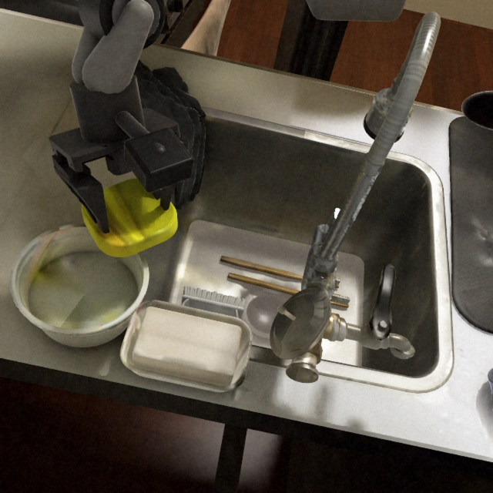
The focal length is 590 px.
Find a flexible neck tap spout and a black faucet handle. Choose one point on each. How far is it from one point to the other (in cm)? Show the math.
Flexible neck tap spout: at (405, 88), depth ≈ 42.3 cm
Black faucet handle: at (378, 312), depth ≈ 52.9 cm
Gap across the image ≈ 17.3 cm
Depth gap = 52.9 − 42.3 = 10.6 cm
Straight-line distance = √(gap across the image² + depth gap²) = √(17.3² + 10.6²) = 20.3 cm
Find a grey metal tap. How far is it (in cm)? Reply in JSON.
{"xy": [295, 326], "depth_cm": 52.4}
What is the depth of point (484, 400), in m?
0.625
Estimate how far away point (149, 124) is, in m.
0.536
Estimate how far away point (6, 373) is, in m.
0.624
